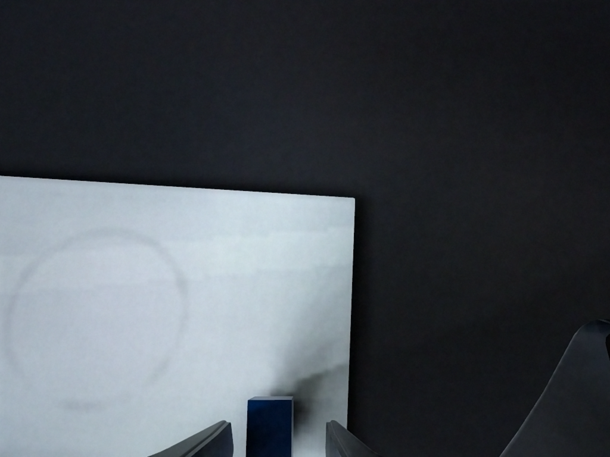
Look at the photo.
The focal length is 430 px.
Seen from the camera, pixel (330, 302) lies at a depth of 15.3cm.
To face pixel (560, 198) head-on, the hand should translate 10.9cm right and 3.6cm up.
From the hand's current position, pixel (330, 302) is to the right.
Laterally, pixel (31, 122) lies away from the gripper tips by 11.0cm left.
